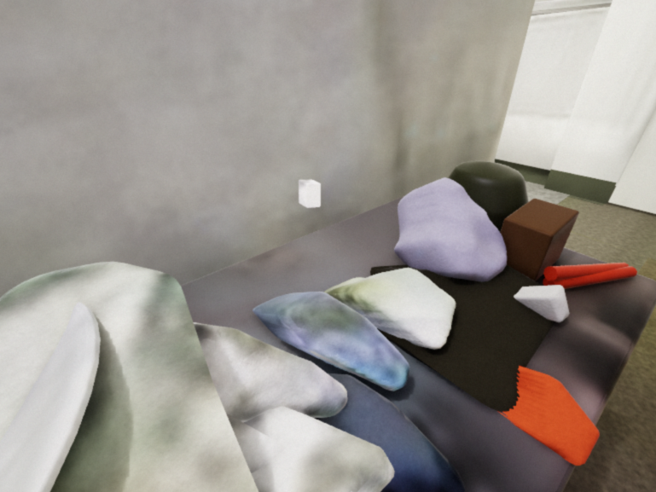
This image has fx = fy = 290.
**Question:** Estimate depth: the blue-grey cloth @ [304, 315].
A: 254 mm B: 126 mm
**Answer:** A

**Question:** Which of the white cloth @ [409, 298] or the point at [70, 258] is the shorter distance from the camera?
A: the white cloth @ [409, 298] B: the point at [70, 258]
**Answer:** A

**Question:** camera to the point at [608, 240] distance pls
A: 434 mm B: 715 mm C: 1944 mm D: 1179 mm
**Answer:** D

